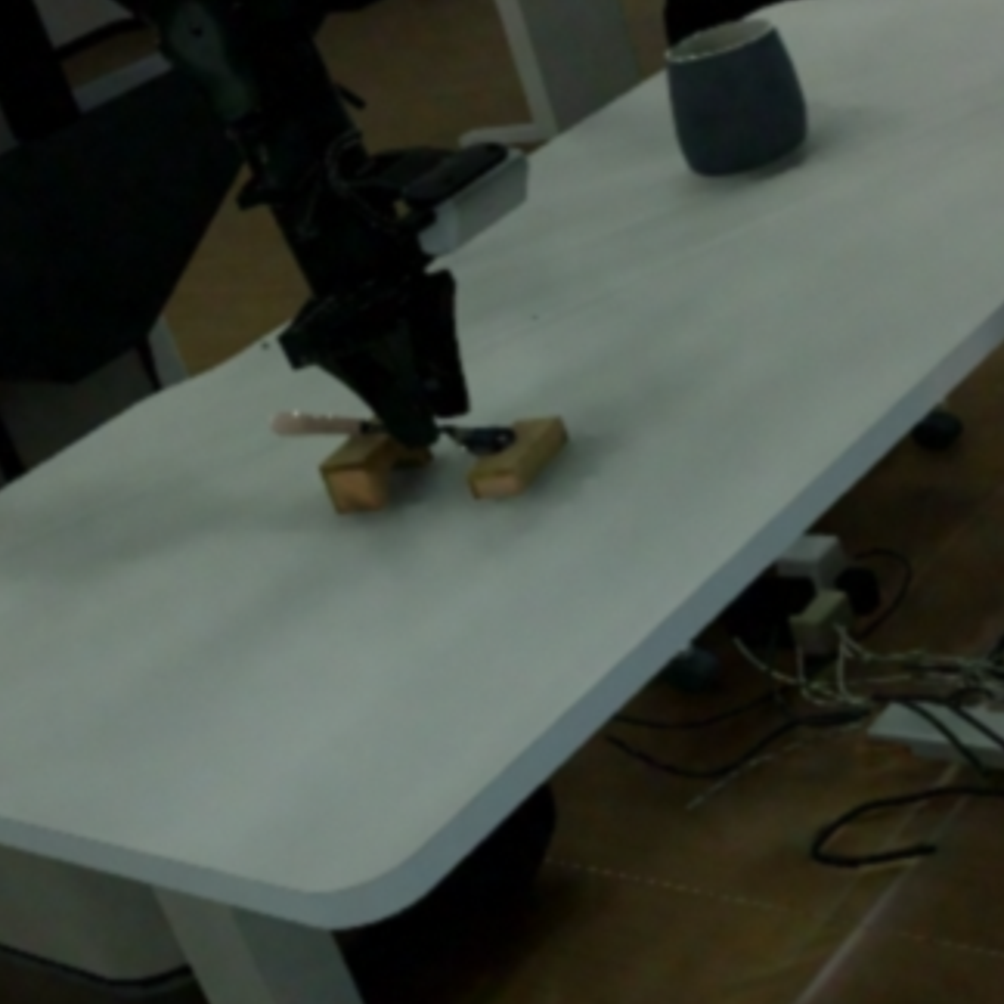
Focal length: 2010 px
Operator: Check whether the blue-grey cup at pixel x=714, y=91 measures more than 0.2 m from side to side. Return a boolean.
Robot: false
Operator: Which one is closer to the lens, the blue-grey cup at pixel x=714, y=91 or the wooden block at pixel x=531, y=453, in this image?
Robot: The wooden block is closest.
